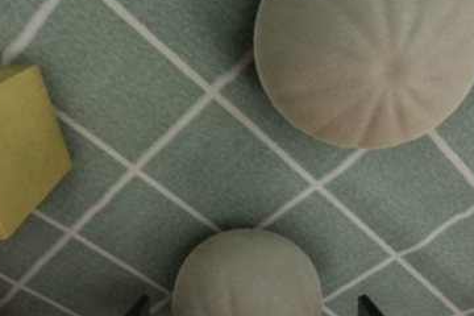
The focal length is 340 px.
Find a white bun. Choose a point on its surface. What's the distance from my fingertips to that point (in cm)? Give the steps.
Where the fingertips would meet: pixel (254, 309), depth ≈ 11.9 cm
White bun: pixel (246, 277), depth ≈ 9.9 cm
Ahead = object depth - fingertip depth = 9.9 - 11.9 = -2.0 cm
Right of the fingertips ≈ -0.2 cm
Down from the fingertips ≈ -2.1 cm
Total distance = √(ahead² + right² + down²) = √((-2.0)² + (-0.2)² + (-2.1)²) = 2.9 cm
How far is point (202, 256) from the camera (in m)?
0.108
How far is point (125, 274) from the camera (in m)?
0.134
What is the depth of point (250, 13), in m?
0.091
